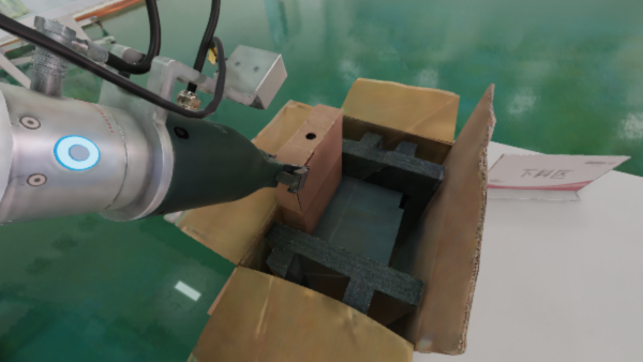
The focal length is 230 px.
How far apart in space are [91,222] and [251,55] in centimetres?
160.5

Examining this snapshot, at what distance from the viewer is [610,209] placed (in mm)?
453

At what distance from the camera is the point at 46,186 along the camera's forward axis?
0.09 meters

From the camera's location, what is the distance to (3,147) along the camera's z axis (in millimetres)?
72

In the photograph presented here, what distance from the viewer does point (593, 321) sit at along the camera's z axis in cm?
34.9

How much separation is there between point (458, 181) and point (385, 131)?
21.5cm

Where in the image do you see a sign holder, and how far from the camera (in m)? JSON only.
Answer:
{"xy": [553, 170], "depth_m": 0.429}

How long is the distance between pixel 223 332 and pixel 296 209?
0.20 metres

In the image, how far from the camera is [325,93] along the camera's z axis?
183.6 cm

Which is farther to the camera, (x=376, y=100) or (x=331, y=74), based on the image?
(x=331, y=74)

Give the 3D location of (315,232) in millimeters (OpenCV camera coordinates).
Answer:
(-12, 111, 498)

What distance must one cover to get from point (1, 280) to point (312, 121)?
1724 millimetres

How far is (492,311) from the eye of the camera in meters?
0.36

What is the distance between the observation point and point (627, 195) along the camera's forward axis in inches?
18.44

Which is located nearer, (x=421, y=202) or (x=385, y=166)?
(x=385, y=166)

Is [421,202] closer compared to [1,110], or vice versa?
[1,110]

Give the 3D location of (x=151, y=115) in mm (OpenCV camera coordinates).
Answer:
(-89, -35, 121)

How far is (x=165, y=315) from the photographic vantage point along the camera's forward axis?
961 mm
